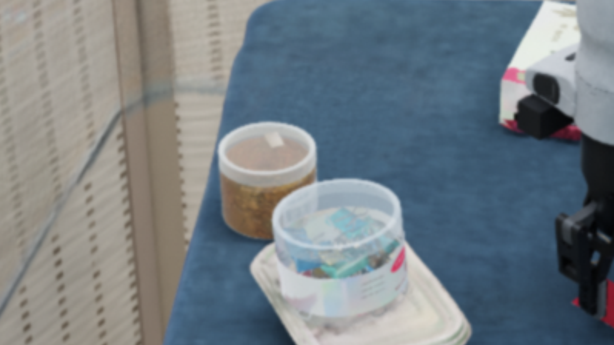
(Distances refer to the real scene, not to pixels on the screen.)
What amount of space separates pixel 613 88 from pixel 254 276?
1.075ft

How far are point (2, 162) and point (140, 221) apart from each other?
27.3 centimetres

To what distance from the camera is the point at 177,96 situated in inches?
110.16

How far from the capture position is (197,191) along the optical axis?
2865 millimetres

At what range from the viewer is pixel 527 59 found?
2.30m

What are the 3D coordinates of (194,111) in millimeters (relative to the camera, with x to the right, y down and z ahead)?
(-124, -67, 2810)

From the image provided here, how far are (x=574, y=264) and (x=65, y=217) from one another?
88.9 centimetres

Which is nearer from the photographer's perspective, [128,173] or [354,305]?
[354,305]

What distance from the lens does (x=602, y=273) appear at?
78.37 inches

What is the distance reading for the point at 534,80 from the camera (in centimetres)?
197.3

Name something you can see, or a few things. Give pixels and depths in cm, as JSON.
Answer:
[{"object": "clear plastic jar", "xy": [347, 284], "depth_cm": 190.4}]

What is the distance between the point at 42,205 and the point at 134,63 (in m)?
0.19

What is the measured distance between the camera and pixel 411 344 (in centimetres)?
191.3

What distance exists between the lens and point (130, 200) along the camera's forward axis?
9.295 ft

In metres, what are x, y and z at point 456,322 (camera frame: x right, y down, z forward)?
(0.114, 0.114, 1.932)

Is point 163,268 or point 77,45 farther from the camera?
point 163,268

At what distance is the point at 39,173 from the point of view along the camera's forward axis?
2681 millimetres

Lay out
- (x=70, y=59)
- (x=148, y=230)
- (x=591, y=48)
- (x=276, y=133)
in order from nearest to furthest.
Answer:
(x=591, y=48), (x=276, y=133), (x=70, y=59), (x=148, y=230)
